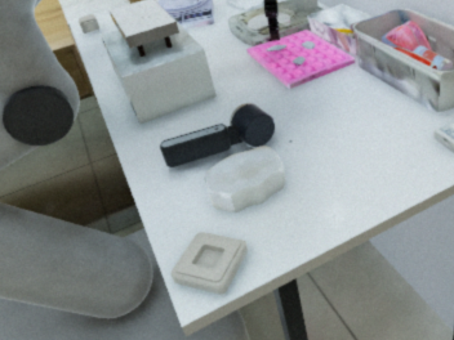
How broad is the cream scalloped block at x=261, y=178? roughly 4 inches
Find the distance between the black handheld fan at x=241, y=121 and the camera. roughly 28 inches
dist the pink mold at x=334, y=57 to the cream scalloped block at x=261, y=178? roughly 16 inches
